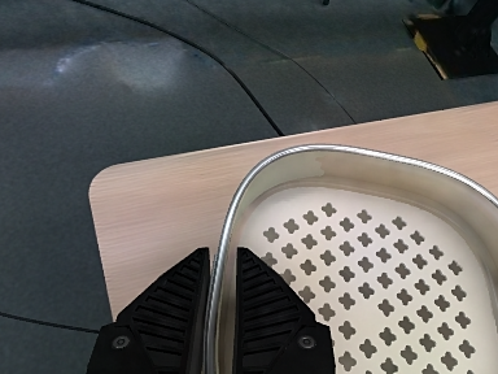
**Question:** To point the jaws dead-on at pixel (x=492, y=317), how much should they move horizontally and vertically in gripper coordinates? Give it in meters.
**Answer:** 0.12 to the right and 0.03 down

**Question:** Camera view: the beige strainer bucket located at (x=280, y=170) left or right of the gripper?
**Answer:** right

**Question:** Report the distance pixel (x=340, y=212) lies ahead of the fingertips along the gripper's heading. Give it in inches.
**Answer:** 2

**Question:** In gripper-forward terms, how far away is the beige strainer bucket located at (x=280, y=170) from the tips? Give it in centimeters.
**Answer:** 4

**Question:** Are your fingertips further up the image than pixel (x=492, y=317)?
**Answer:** yes

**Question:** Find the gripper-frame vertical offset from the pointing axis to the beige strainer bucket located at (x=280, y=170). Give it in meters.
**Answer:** 0.03 up

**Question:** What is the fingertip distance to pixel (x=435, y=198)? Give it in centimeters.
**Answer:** 12

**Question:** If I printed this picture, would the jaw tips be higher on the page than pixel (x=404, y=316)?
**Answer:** yes

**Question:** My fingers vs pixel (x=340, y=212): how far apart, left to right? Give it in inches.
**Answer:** 2 to the right

